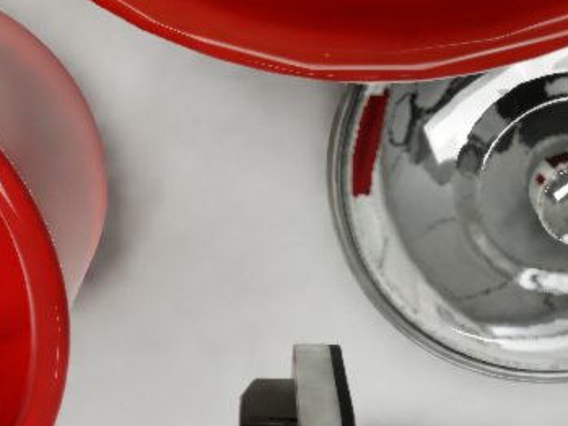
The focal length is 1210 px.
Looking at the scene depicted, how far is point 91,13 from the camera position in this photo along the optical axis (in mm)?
242

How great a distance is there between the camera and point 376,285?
0.844 ft

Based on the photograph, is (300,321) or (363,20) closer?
(363,20)

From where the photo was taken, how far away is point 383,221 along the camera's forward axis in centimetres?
24.6

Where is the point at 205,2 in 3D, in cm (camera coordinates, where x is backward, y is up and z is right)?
(-18.8, 3.3, -1.2)

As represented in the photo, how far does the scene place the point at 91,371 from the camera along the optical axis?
267mm

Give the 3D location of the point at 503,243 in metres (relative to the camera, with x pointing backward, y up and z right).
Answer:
(-0.243, -0.006, 0.044)

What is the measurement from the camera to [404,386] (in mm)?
267

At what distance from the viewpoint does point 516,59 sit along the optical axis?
0.188 meters

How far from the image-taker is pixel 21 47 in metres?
0.229

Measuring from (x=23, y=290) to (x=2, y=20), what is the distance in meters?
0.059

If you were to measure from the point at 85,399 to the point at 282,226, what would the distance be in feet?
0.198

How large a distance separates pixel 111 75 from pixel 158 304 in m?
0.051

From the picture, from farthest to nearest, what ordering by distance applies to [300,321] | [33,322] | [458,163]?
[300,321]
[458,163]
[33,322]

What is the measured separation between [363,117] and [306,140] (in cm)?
1.4

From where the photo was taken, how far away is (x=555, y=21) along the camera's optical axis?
7.32 inches

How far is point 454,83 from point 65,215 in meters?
0.080

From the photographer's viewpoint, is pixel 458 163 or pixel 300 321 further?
pixel 300 321

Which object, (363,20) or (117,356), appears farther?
(117,356)

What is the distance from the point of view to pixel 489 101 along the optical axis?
0.772 ft

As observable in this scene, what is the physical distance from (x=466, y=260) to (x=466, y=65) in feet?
0.220

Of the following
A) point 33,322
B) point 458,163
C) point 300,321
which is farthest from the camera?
point 300,321

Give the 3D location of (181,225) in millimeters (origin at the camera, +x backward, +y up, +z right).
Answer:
(-256, -3, -22)
